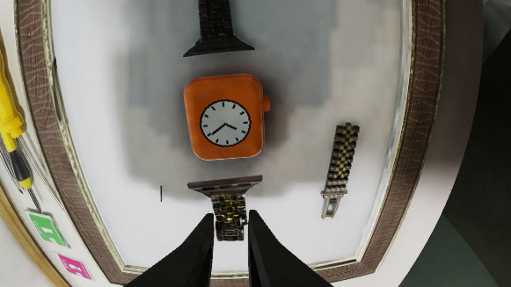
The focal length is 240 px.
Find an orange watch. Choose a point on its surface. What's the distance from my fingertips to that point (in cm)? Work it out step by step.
Where the fingertips would meet: pixel (231, 220), depth ≈ 10.9 cm
Orange watch: pixel (227, 109), depth ≈ 10.2 cm
Ahead = object depth − fingertip depth = 10.2 − 10.9 = -0.7 cm
Right of the fingertips ≈ -0.1 cm
Down from the fingertips ≈ -5.3 cm
Distance = √(ahead² + right² + down²) = √((-0.7)² + (-0.1)² + (-5.3)²) = 5.3 cm
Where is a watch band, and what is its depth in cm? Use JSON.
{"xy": [233, 204], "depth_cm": 10.1}
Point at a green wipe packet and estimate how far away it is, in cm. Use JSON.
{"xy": [46, 233], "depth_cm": 16.4}
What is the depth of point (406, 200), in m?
0.135
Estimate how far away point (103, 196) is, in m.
0.136
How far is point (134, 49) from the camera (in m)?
0.103
